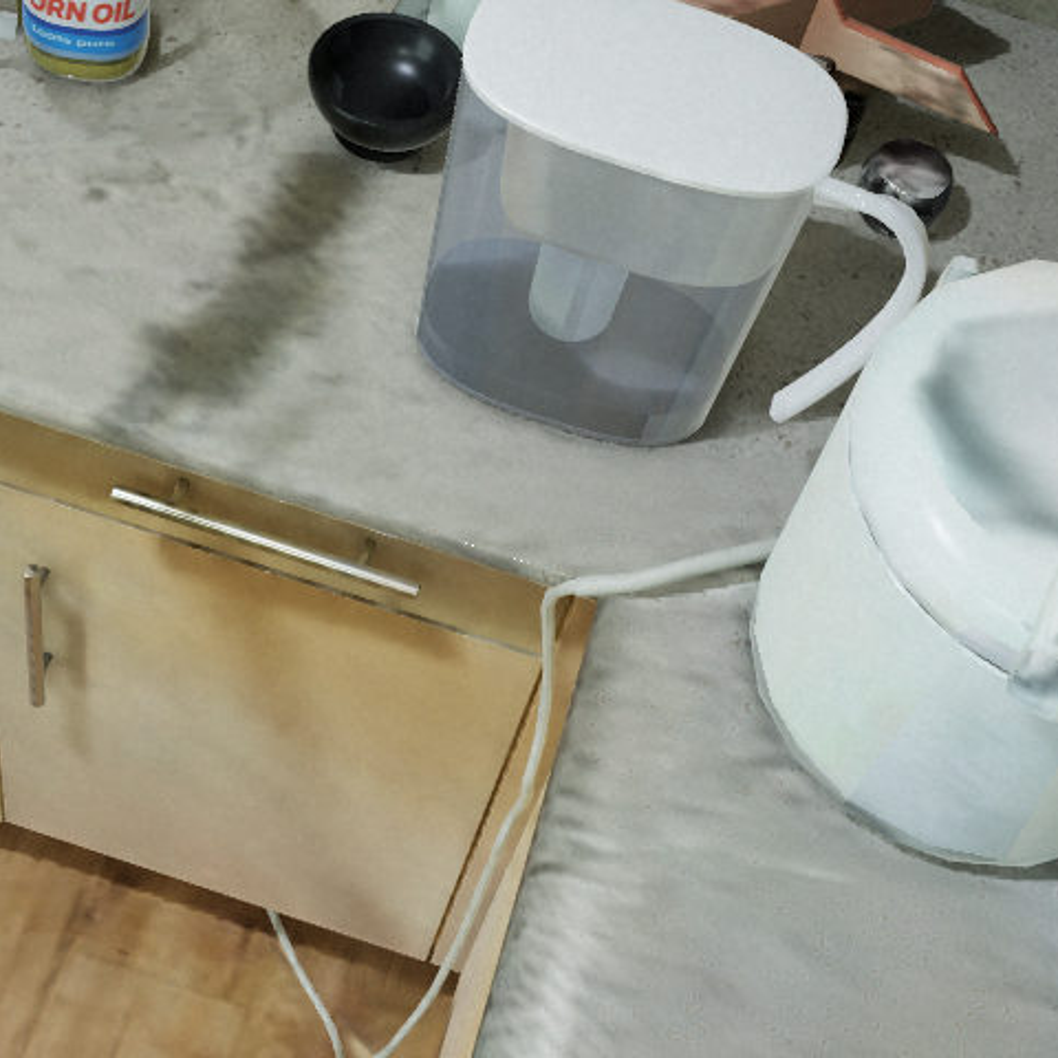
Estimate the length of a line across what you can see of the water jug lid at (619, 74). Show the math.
Physical size ≈ 21.0 cm
Opposite edges: (469, 26), (841, 145)
Size in pixels = √((841 - 469)² + (145 - 26)²) = 391 px
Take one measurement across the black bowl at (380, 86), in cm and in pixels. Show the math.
Physical size ≈ 10.2 cm
Opposite edges: (369, 160), (393, 13)
Size in pixels = √((393 - 369)² + (160 - 13)²) = 149 px
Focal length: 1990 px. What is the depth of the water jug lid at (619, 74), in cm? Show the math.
Depth = focal length × physical size / size in pixels = 1990 × 21.0 / 391 = 106.9 cm
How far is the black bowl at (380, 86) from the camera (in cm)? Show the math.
Depth = focal length × physical size / size in pixels = 1990 × 10.2 / 149 = 136.2 cm
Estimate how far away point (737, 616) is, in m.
1.198
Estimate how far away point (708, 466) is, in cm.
125.5
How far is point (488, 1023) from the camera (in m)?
1.047
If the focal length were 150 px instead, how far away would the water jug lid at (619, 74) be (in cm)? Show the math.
Depth = focal length × physical size / size in pixels = 150 × 21.0 / 391 = 8.1 cm
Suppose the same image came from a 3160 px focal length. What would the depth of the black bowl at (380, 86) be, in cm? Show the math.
Depth = focal length × physical size / size in pixels = 3160 × 10.2 / 149 = 216.3 cm
